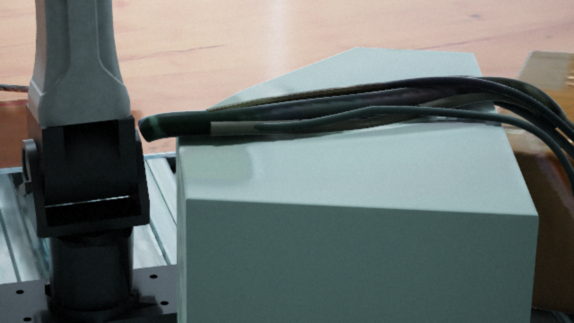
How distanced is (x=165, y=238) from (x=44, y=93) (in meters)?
0.231

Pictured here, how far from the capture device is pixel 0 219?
1491mm

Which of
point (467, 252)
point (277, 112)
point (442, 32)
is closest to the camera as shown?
point (467, 252)

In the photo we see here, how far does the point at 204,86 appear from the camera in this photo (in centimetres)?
171.4

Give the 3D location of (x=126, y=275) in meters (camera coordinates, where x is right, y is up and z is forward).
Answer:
(-0.115, -0.082, 1.317)

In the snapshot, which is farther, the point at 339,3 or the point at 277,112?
the point at 339,3

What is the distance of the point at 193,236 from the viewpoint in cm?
109.7

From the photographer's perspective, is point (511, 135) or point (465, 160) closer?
point (465, 160)

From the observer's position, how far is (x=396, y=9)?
190.3cm

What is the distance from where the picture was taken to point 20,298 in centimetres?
133.6

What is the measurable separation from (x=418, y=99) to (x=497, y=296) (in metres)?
0.160

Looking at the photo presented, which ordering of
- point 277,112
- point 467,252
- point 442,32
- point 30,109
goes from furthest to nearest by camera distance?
point 442,32, point 30,109, point 277,112, point 467,252

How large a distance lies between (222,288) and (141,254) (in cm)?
32.7

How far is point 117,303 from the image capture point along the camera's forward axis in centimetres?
131.5

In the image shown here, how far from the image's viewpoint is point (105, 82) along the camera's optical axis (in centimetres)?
126.8

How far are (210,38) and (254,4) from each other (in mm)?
105

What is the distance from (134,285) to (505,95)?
32.2 cm

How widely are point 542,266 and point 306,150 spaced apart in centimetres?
27.7

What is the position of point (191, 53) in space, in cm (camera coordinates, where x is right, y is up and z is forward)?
(-9.3, 10.5, 178.5)

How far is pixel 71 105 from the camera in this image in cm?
126.6

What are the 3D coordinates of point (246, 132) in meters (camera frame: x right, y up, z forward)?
(-0.026, 0.018, 1.158)

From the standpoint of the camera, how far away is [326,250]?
1095 mm
